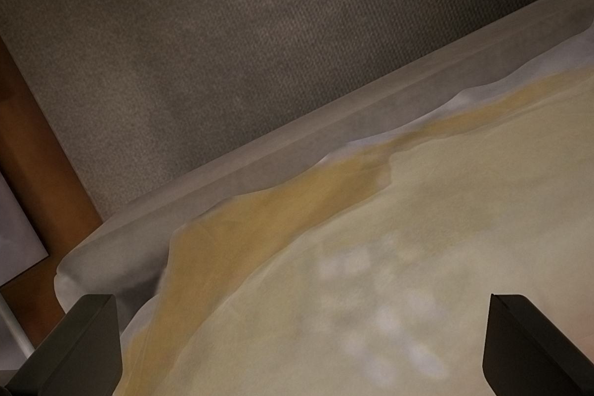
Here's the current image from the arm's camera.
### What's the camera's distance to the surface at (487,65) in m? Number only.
0.47

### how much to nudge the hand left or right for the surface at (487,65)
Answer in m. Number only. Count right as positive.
0.17

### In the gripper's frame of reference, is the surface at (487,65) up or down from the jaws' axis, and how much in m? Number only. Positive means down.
-0.05

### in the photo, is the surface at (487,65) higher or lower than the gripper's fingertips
higher

